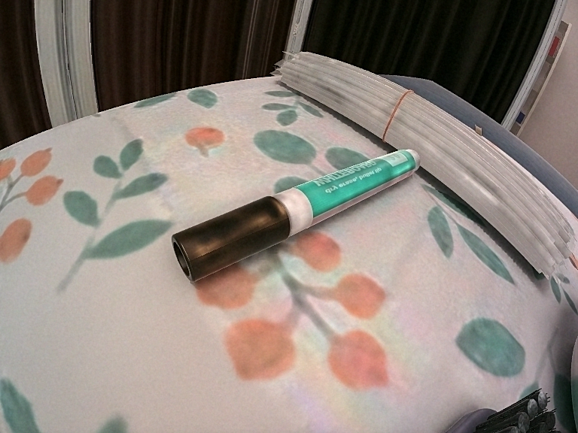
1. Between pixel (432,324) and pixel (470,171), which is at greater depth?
pixel (470,171)
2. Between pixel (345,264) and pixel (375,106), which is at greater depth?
pixel (375,106)
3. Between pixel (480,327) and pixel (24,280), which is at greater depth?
pixel (480,327)
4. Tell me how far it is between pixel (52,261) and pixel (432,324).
13.6 cm
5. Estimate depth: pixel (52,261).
6.9 cm
